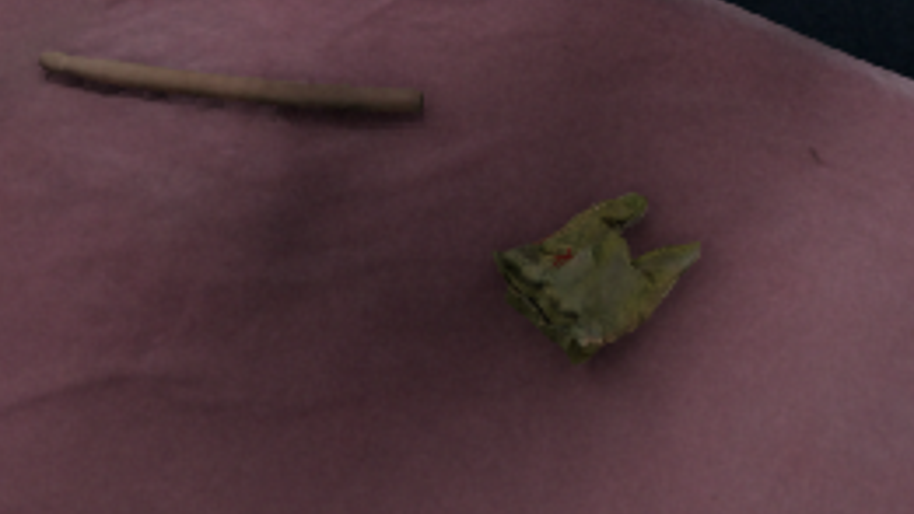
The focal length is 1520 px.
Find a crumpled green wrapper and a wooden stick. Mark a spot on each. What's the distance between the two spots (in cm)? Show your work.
Crumpled green wrapper: at (572, 267), depth ~ 87.8 cm
Wooden stick: at (383, 96), depth ~ 94.8 cm
Difference across the image ~ 15.7 cm
Depth difference = 94.8 - 87.8 = 7.0 cm
Straight-line distance = sqrt(difference across the image**2 + depth difference**2) = sqrt(15.7**2 + 7.0**2) = 17.2 cm
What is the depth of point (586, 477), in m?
0.851
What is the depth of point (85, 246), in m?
0.906
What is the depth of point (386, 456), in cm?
85.2
